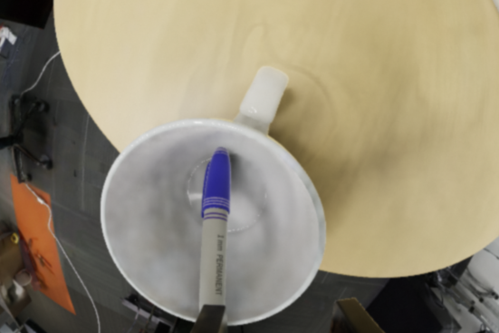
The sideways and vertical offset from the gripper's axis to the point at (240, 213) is 0.020 metres to the left and 0.022 metres up.
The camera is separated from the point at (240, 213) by 0.183 metres.
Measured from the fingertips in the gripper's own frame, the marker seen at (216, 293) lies 0.029 metres to the left, 0.014 metres down and 0.049 metres forward.
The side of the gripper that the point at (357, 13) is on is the right.
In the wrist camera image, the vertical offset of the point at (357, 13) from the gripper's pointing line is 0.199 metres up.
